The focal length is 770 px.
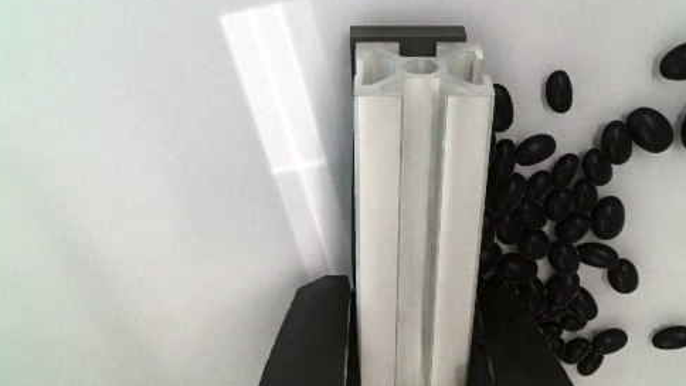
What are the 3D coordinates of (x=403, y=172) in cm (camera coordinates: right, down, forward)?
(0.9, -0.3, 12.0)

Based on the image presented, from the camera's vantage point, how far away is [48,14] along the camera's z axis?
128 mm

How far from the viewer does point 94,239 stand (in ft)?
0.501

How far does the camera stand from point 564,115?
0.443 ft

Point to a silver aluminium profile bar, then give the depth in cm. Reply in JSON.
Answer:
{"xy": [401, 91], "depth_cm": 11.2}

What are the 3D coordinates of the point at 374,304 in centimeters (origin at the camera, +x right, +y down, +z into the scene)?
(0.5, 1.8, 12.7)

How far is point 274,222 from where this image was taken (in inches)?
5.87

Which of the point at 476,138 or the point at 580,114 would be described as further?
the point at 580,114

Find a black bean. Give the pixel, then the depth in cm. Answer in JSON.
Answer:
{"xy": [560, 261], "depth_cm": 14.7}

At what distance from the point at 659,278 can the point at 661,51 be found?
1.98 inches

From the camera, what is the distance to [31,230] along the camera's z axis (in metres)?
0.152

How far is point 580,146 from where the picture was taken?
5.44 inches

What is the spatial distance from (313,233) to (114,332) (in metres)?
0.051

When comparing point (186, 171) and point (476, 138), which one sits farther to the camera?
point (186, 171)

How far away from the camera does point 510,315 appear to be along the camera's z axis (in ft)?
0.451

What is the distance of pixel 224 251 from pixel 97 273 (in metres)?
0.027

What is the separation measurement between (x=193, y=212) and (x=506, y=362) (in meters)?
0.065

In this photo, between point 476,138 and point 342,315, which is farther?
point 342,315

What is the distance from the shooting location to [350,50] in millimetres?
124
